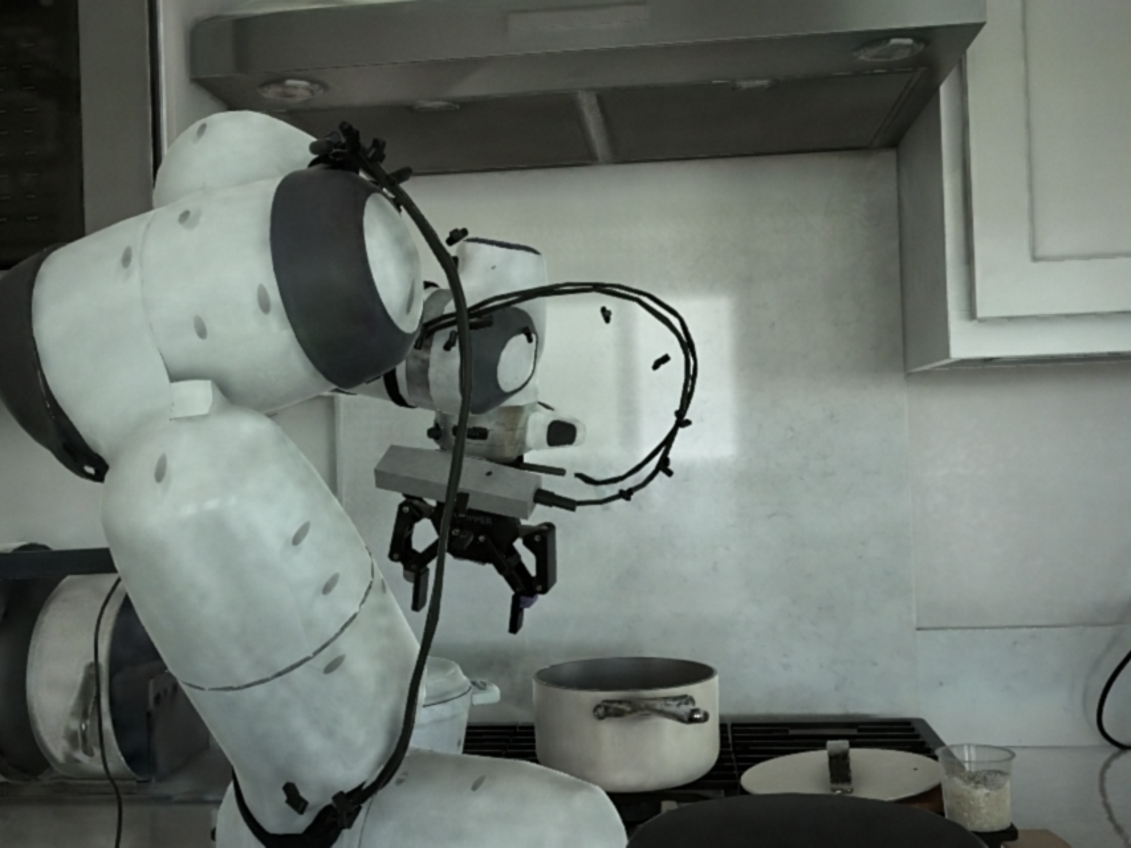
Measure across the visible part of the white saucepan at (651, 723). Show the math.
Actual size: about 19.2 cm
Opposite edges: (534, 726), (718, 722)
Apparent size = sqrt((718 - 534)^2 + (726 - 722)^2) = 184 px
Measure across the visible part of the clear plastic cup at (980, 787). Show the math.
Actual size: about 6.0 cm
Opposite edges: (941, 785), (1011, 790)
Apparent size = sqrt((1011 - 941)^2 + (790 - 785)^2) = 70 px
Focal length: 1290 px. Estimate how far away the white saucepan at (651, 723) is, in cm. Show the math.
Depth = focal length * actual size / apparent size = 1290 * 19.2 / 184 = 134.6 cm
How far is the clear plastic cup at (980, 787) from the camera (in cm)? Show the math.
Depth = focal length * actual size / apparent size = 1290 * 6.0 / 70 = 110.6 cm
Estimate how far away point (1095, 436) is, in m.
1.671
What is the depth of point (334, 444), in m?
1.786
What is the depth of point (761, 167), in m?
1.698
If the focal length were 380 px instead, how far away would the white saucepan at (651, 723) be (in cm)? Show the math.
Depth = focal length * actual size / apparent size = 380 * 19.2 / 184 = 39.7 cm
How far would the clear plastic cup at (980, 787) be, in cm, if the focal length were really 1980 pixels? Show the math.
Depth = focal length * actual size / apparent size = 1980 * 6.0 / 70 = 169.7 cm
